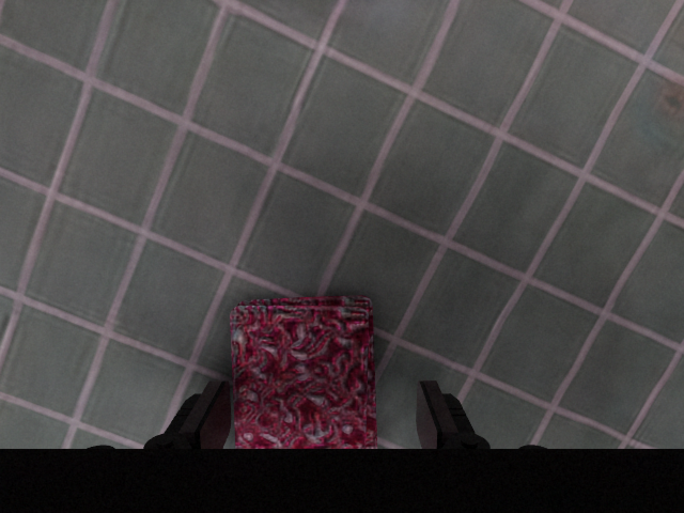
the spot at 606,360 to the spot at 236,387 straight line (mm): 160
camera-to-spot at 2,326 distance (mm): 194
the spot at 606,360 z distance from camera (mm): 201
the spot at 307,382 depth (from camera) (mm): 195
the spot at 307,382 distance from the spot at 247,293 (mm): 45
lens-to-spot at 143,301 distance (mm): 193
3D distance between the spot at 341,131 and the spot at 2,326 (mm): 163
